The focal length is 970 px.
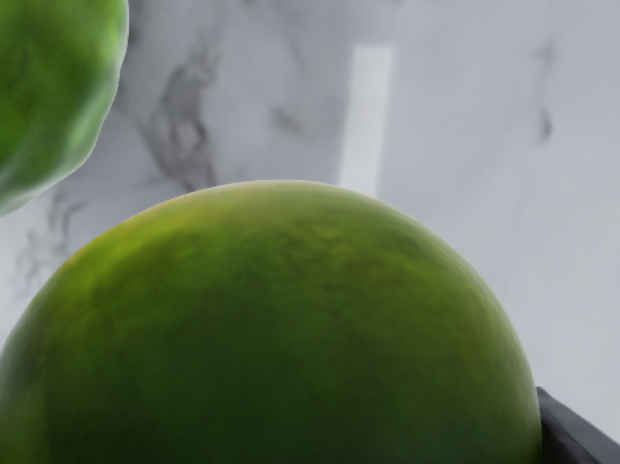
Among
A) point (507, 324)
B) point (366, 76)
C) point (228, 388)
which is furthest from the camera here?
point (366, 76)

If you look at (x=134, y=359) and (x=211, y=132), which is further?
(x=211, y=132)

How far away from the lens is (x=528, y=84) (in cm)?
19.5

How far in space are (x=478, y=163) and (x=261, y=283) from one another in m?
0.103

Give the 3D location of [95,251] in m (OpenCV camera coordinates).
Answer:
(-0.027, 0.002, 0.120)

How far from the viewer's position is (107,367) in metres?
0.106

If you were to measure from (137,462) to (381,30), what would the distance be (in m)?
0.110

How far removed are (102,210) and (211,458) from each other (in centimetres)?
10.1

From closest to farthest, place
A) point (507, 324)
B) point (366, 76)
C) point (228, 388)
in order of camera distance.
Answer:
1. point (228, 388)
2. point (507, 324)
3. point (366, 76)

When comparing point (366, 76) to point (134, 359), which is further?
point (366, 76)

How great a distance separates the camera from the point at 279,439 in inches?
4.03

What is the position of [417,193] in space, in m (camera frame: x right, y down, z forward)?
(0.022, -0.008, 0.201)

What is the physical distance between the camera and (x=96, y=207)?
7.60 inches

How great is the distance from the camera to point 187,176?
0.634 feet

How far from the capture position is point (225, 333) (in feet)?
0.344

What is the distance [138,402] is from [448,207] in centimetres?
11.3

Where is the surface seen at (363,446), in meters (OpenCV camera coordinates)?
(0.006, 0.023, 0.104)

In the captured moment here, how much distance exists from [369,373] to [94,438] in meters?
0.031

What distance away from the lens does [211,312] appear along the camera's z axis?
0.106 metres

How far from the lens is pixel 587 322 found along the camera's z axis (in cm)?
21.9

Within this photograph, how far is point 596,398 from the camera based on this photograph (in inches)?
8.94

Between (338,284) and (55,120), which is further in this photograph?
(55,120)

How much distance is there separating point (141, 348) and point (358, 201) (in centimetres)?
3.4
